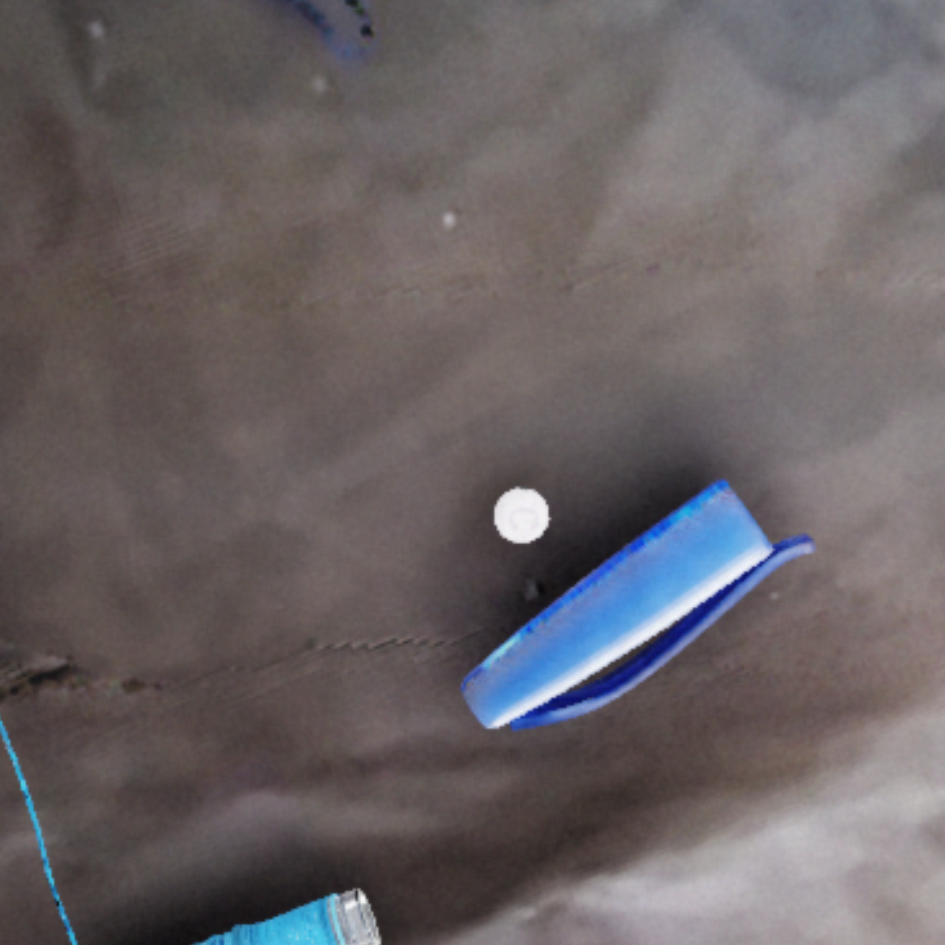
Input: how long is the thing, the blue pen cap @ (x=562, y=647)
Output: Approximately 4.2cm.
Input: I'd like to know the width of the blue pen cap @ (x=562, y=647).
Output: Approximately 1.5cm.
